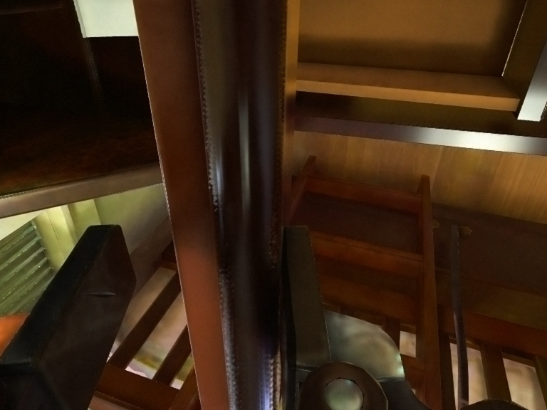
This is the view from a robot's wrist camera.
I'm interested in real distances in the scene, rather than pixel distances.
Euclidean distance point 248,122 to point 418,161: 1246 mm
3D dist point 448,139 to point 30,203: 393 mm
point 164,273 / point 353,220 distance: 575 mm
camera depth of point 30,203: 308 mm
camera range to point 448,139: 382 mm
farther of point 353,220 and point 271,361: Point 353,220
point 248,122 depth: 49 mm
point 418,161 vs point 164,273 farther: Point 418,161
